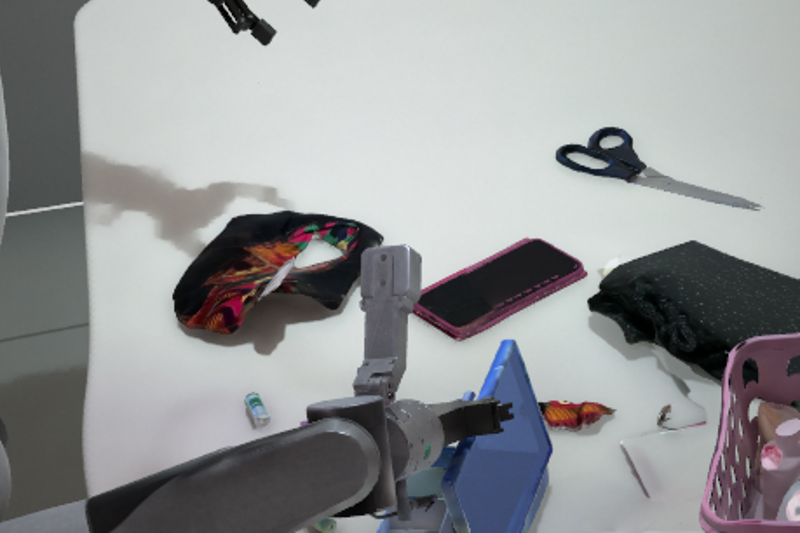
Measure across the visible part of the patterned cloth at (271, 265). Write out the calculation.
Real size: about 20.1 cm
Edges: (174, 288), (383, 240)
Apparent size = sqrt((383 - 174)^2 + (288 - 240)^2) = 214 px
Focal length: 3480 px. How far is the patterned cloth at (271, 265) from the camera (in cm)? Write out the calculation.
Depth = focal length * real size / apparent size = 3480 * 20.1 / 214 = 326.9 cm
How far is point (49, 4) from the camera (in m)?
4.69
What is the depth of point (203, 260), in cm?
328.6
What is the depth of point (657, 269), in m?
3.12
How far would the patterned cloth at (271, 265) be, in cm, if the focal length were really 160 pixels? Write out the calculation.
Depth = focal length * real size / apparent size = 160 * 20.1 / 214 = 15.0 cm
